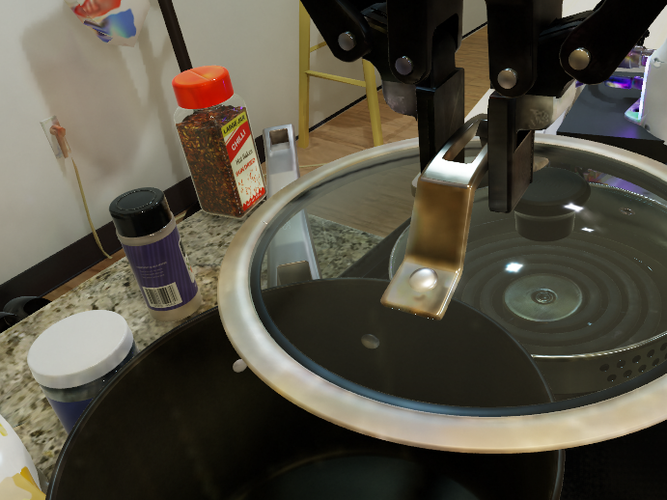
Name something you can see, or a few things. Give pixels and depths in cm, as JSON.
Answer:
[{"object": "small spice jar", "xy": [154, 257], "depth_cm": 56.3}, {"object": "glass lid", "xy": [430, 297], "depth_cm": 19.3}]

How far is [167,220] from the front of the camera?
56.1cm

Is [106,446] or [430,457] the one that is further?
[430,457]

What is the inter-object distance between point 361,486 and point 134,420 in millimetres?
122

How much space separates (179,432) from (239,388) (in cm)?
3.4

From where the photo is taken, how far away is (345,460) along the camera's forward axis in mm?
358

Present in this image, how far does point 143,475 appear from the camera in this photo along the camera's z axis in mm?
293

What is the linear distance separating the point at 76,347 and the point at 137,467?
7.55 inches

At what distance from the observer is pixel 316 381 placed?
0.608 ft

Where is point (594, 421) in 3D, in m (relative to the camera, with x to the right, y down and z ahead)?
(0.063, 0.041, 0.161)

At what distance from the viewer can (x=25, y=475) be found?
1.401 feet

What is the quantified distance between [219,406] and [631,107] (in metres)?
0.733

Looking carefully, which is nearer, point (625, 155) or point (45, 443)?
point (625, 155)

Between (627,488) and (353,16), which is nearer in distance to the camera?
(353,16)

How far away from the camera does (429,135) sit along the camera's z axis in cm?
20.4

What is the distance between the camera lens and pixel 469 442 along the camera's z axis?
0.162 m

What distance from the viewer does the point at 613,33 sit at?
0.523 ft

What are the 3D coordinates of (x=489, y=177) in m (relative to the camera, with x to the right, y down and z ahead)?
(0.046, -0.021, 0.201)
